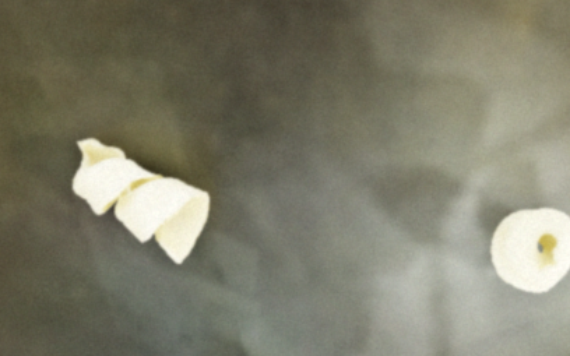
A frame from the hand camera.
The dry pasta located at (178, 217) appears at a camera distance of 15.7 centimeters.
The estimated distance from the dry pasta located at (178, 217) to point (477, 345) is 10.7 centimeters.
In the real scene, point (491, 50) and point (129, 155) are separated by 10.7 centimeters, point to point.
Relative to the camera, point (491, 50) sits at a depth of 12.3 centimeters.
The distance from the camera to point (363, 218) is 14.9 centimeters.
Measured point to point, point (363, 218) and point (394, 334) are 4.5 centimeters apart.
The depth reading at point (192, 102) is 14.5 centimeters.
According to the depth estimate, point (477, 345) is 15.9 centimeters from the camera.
